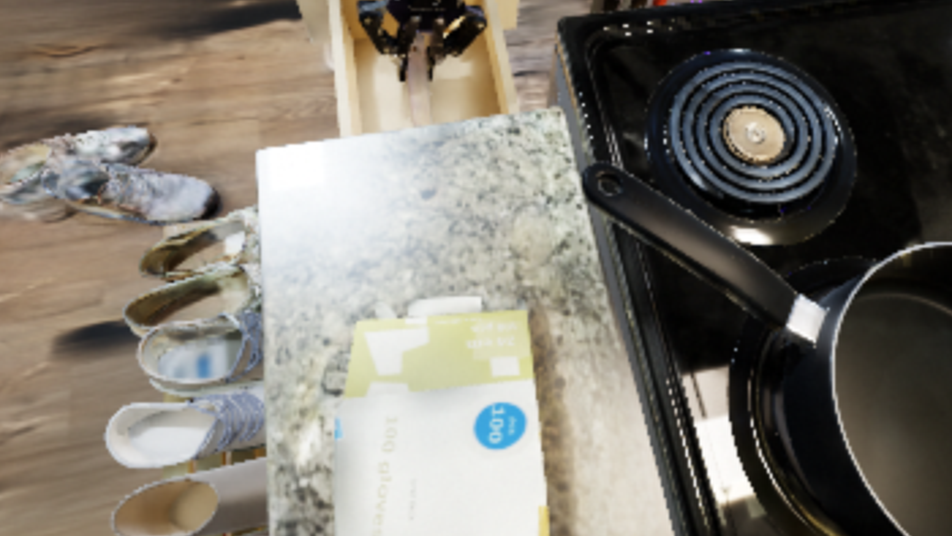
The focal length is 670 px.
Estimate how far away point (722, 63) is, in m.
0.62
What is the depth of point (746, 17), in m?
0.65
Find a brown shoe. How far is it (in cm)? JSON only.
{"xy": [205, 491], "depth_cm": 81.3}
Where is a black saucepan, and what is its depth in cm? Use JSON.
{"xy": [907, 433], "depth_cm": 47.8}
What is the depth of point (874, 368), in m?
0.49
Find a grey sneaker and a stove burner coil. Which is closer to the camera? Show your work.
Grey sneaker: at (93, 199), depth ≈ 134.3 cm
Stove burner coil: at (743, 129), depth ≈ 58.1 cm
Depths: 58.1 < 134.3
Closer to the camera: stove burner coil
